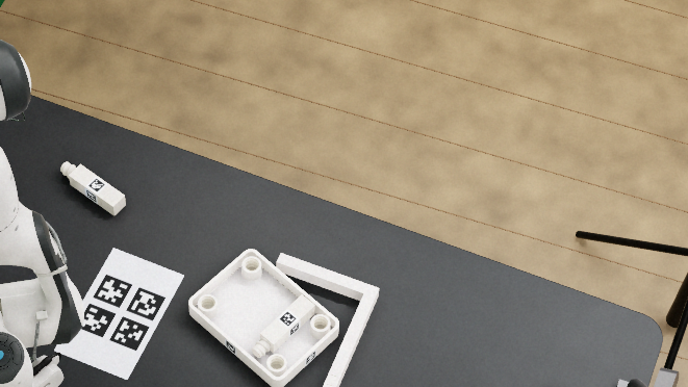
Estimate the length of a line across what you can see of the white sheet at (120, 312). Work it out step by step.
Actual size ≈ 13.0 cm
Edge pixels: (86, 294), (153, 331)
Apparent size = √((153 - 86)² + (331 - 294)²) = 77 px
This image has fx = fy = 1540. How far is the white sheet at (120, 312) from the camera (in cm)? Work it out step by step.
Distance from the camera = focal length × actual size / apparent size = 1540 × 13.0 / 77 = 260.0 cm
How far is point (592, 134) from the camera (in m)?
3.665
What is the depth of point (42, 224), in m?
2.054
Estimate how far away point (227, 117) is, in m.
3.607
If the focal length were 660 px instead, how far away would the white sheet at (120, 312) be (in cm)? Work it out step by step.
Distance from the camera = focal length × actual size / apparent size = 660 × 13.0 / 77 = 111.4 cm
